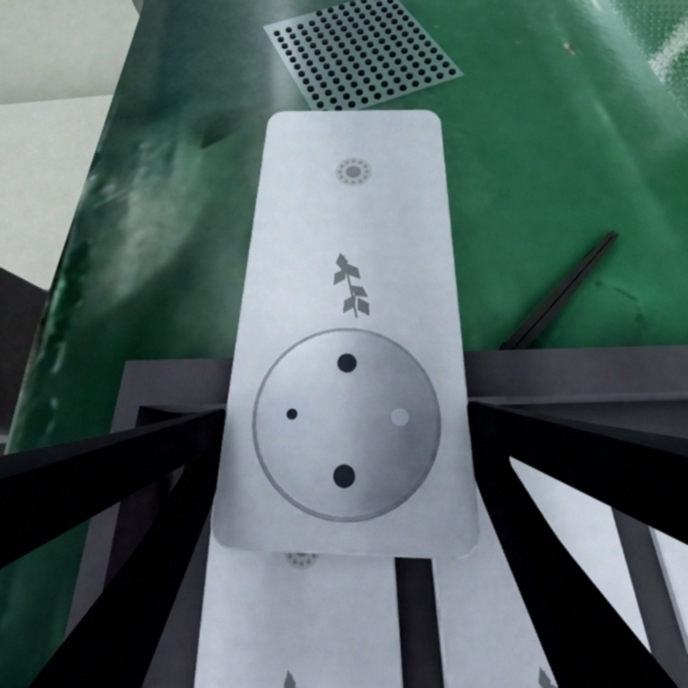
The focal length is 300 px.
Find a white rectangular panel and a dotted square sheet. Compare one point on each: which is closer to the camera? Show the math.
White rectangular panel: at (357, 276), depth ≈ 10.2 cm
Dotted square sheet: at (348, 62), depth ≈ 22.7 cm
Compare the depths: 10.2 < 22.7
Closer to the camera: white rectangular panel
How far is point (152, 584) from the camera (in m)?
0.06
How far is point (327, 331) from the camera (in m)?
0.10
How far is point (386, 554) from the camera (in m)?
0.08
